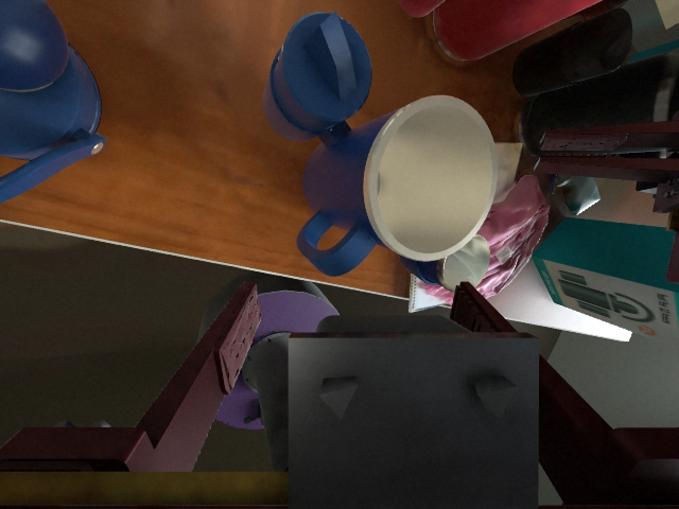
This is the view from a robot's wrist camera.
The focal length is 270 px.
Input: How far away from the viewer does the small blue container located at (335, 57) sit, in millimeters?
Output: 183
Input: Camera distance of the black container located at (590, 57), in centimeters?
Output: 34.3
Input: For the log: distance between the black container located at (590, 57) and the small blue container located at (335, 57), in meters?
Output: 0.376
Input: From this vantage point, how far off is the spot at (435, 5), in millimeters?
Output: 330
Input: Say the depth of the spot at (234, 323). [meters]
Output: 0.101
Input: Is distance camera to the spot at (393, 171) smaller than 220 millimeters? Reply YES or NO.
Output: NO
